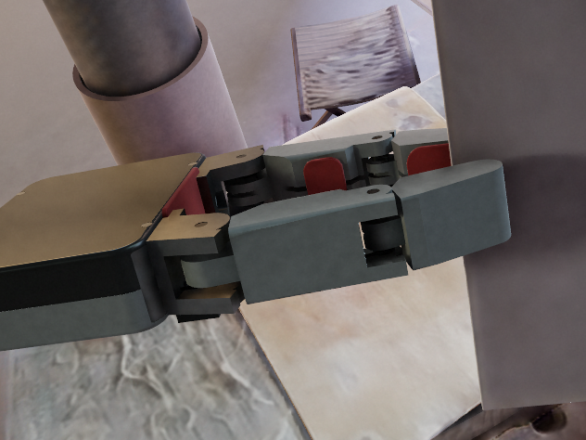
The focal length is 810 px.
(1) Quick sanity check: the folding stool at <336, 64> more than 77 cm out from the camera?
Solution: yes
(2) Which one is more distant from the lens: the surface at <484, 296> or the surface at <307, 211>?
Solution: surface at <484, 296>
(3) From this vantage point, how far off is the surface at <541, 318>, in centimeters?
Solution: 40.9
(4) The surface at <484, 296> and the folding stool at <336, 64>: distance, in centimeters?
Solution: 139.5
